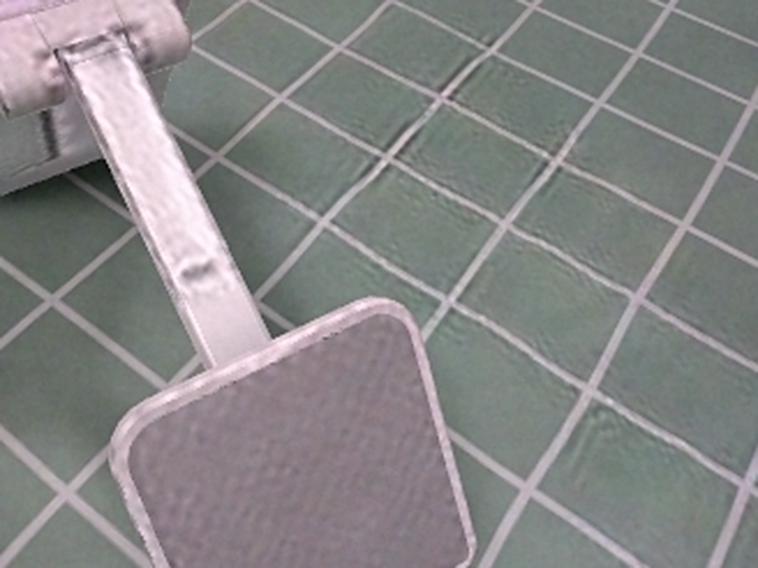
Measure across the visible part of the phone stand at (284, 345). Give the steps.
Physical size ≈ 5.7 cm
Opposite edges: (117, 424), (387, 298)
Size in the image = √((387 - 117)² + (424 - 298)²) = 298 px
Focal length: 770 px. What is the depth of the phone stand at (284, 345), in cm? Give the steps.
Distance = focal length × physical size / size in the image = 770 × 5.7 / 298 = 14.7 cm
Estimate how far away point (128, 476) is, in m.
0.137
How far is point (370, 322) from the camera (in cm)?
15.1
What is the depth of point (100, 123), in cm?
16.6
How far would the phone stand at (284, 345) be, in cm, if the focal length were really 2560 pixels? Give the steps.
Distance = focal length × physical size / size in the image = 2560 × 5.7 / 298 = 49.0 cm
